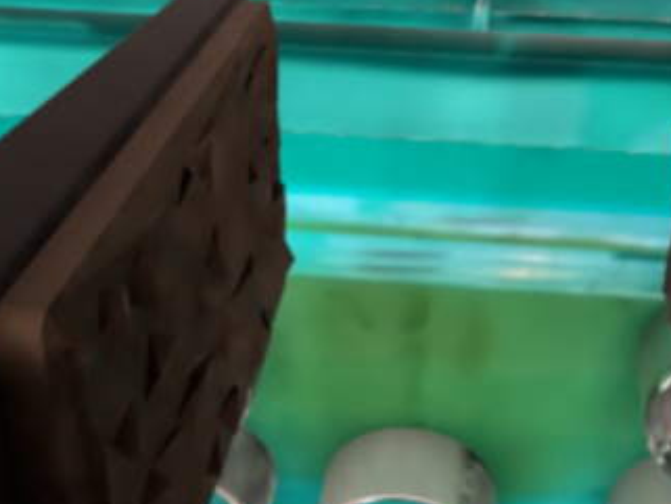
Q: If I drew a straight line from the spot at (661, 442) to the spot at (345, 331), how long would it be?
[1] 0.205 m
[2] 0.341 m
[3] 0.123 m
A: 3
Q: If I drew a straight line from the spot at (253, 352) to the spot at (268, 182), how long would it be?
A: 0.013 m
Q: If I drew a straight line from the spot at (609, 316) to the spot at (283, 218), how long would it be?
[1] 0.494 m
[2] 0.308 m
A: 2
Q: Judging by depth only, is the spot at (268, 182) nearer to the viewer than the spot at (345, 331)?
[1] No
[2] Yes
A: 2
